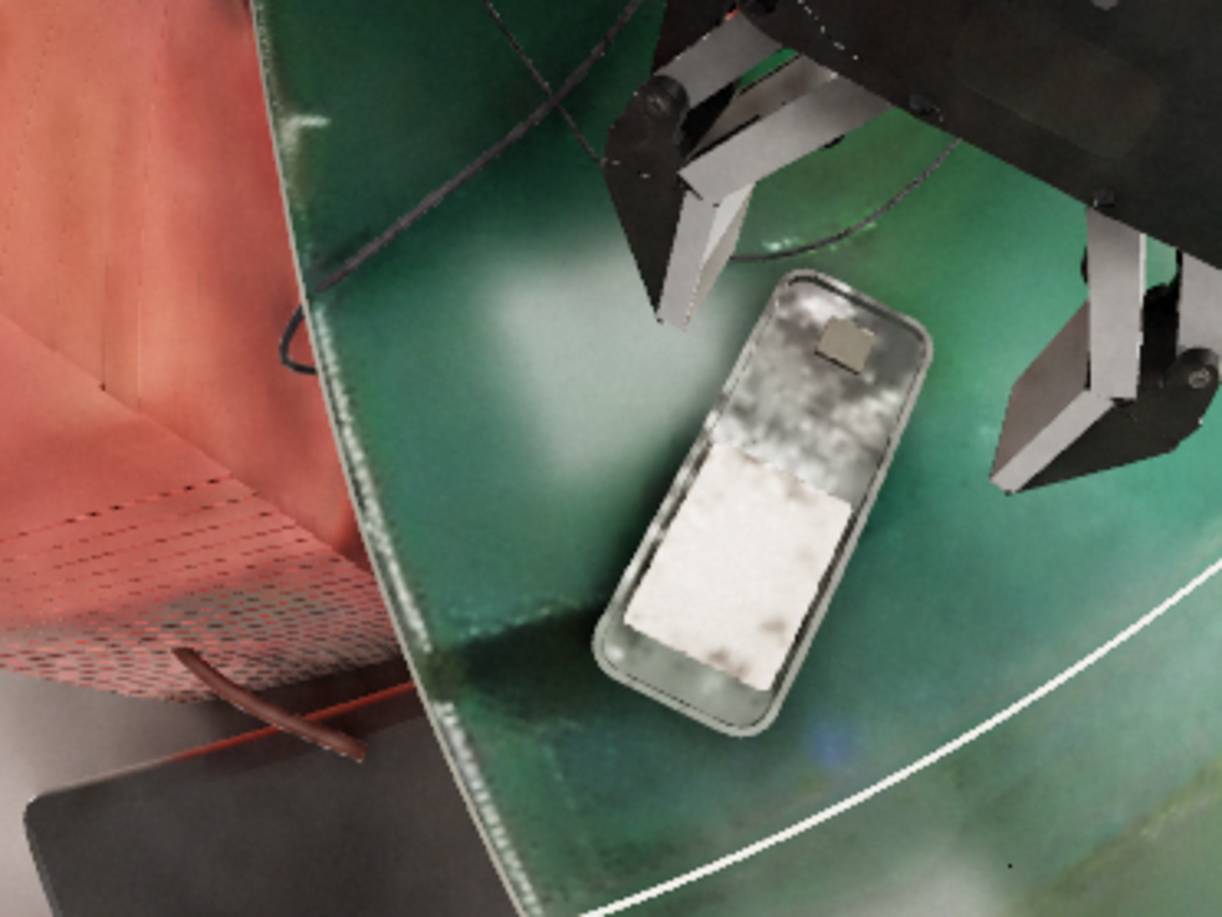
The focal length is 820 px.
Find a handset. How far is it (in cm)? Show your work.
Pixel: (813, 484)
Endpoints: (687, 460), (856, 545)
Size in the image = sqrt((856 - 687)^2 + (545 - 460)^2) = 189 px
Physical size ≈ 4.7 cm
Distance = focal length * physical size / size in the image = 820 * 4.7 / 189 = 20.4 cm
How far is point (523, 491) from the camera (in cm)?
20.6
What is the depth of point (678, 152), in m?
0.130
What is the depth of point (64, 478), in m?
0.247
